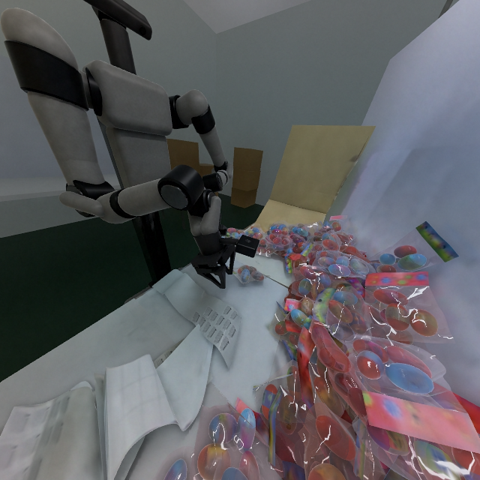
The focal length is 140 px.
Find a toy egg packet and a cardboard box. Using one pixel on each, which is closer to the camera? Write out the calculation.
Toy egg packet: pixel (247, 428), depth ~ 20.3 cm
Cardboard box: pixel (310, 194), depth ~ 73.2 cm
Compare the depths: 20.3 < 73.2
Answer: toy egg packet
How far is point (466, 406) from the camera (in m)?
0.178
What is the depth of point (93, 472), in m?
0.177
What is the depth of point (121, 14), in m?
0.356
